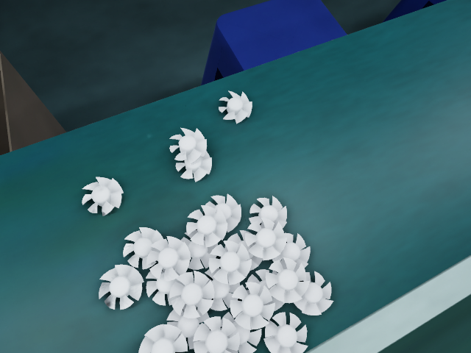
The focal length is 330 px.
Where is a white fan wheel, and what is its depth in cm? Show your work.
Pixel: (109, 190)
Edges: (103, 177), (103, 216)
Size in the image = 216 - 177 = 39 px
Real size ~ 4.6 cm
Distance from the camera = focal length * real size / size in the image = 330 * 4.6 / 39 = 38.9 cm
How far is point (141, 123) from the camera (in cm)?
42.7
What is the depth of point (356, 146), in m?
0.44
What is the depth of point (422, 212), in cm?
40.7
